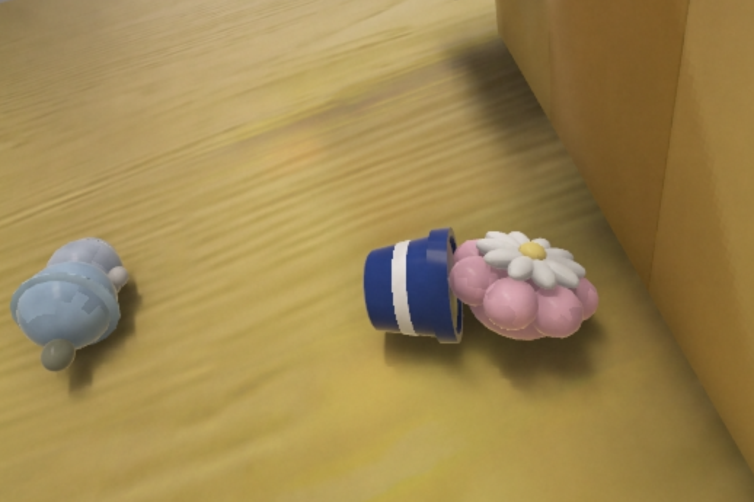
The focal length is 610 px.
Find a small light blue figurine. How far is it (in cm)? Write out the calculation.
Pixel: (54, 320)
Opposite edges: (26, 336), (122, 262)
Size in pixels = sqrt((122 - 26)^2 + (336 - 262)^2) = 121 px
Physical size ≈ 2.7 cm
Distance = focal length * physical size / size in pixels = 610 * 2.7 / 121 = 13.6 cm
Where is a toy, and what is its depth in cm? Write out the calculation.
Pixel: (437, 274)
Opposite edges: (362, 285), (592, 285)
Size in pixels = 592 - 362 = 230 px
Physical size ≈ 4.4 cm
Distance = focal length * physical size / size in pixels = 610 * 4.4 / 230 = 11.7 cm
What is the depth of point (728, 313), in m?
0.094
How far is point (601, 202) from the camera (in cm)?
14.5
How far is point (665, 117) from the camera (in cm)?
10.1
